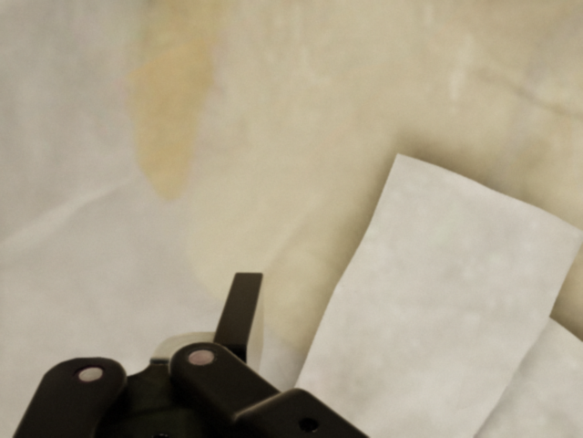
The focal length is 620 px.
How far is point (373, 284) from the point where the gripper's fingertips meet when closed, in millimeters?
26

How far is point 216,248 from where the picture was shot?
20.8 cm

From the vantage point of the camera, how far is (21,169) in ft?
0.62

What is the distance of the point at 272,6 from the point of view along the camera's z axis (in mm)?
174

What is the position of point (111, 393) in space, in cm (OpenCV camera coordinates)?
(-2.9, 2.8, 10.0)

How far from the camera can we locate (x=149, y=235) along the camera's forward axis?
20.2 centimetres

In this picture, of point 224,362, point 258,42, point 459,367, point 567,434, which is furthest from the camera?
point 567,434

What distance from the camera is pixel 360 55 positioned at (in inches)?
6.98

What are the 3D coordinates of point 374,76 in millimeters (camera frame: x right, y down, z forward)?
(24, -41, 179)

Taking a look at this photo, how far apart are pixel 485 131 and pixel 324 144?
48 millimetres

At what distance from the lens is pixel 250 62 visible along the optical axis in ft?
0.59

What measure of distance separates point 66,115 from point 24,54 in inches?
0.76

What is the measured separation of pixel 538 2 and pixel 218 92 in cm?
9.0

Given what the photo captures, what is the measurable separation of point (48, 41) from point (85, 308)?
0.309 ft

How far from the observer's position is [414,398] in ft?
0.66

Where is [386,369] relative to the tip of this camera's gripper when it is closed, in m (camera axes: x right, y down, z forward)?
(-0.006, 0.028, 0.026)

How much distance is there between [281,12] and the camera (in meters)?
0.17

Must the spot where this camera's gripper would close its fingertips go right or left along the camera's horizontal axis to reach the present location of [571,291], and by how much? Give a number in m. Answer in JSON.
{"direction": "right", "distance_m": 0.062}

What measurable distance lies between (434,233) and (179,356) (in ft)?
0.33

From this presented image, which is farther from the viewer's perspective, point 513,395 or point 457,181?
point 513,395

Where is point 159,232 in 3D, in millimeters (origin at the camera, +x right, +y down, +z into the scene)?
(-43, 4, 201)

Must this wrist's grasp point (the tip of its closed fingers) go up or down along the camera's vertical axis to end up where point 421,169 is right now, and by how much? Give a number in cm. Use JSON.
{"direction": "up", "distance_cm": 3.4}

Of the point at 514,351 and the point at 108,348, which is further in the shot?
the point at 108,348

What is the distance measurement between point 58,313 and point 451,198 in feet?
0.46

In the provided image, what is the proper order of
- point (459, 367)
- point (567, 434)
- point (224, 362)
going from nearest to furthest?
point (224, 362) < point (459, 367) < point (567, 434)

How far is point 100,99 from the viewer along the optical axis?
0.18 metres

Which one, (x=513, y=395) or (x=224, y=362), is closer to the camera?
(x=224, y=362)
